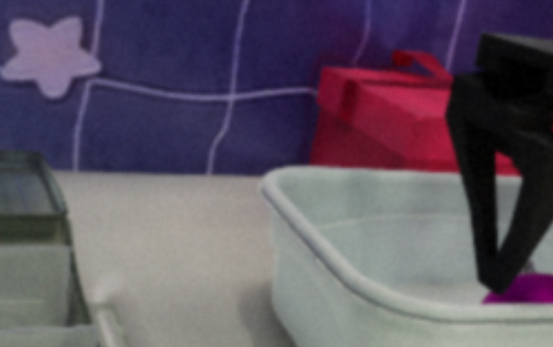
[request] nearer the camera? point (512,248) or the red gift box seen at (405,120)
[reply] point (512,248)
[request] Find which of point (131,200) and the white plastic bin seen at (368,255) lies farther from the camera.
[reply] point (131,200)
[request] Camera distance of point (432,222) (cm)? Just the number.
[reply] 42.8
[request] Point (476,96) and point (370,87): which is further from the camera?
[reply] point (370,87)
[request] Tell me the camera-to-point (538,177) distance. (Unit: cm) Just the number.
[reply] 26.6
